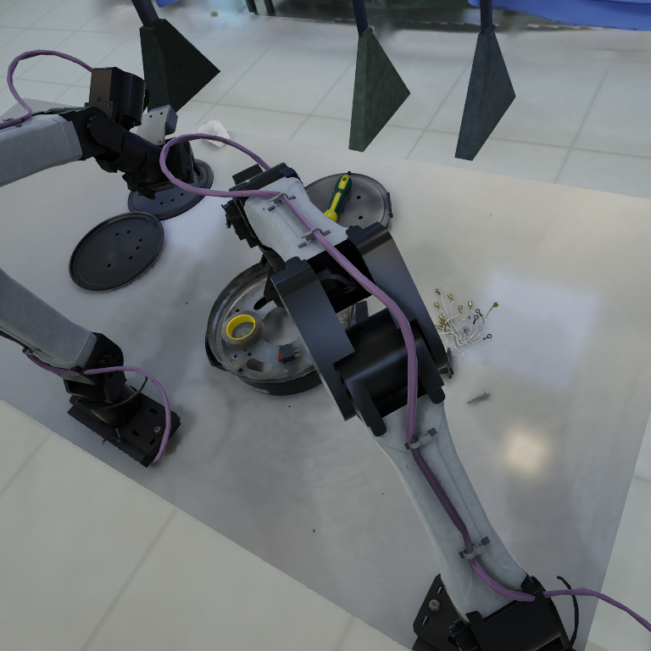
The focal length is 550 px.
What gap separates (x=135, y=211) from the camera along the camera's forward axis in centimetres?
118.7

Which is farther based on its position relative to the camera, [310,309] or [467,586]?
[467,586]

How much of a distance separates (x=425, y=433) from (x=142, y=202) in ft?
3.278

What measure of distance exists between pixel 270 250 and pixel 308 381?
251mm

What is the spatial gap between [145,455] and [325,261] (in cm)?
52.2

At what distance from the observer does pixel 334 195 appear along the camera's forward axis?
1008 mm

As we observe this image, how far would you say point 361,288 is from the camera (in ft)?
1.396

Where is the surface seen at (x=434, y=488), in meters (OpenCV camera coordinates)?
(0.083, 0.124, 0.418)

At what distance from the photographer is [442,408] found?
41.9cm

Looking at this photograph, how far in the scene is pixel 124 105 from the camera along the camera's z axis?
755 mm

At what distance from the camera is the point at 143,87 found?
0.778 metres

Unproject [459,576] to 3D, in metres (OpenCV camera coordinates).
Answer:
(0.107, 0.202, 0.440)

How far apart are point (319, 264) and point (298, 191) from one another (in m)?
0.135

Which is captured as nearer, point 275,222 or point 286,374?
point 275,222

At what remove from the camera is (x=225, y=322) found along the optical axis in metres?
0.876

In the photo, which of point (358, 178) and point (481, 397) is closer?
point (481, 397)

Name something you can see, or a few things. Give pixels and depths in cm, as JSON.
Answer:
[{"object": "dark round lid", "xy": [102, 247], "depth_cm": 115.5}]

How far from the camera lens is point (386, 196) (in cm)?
101.4
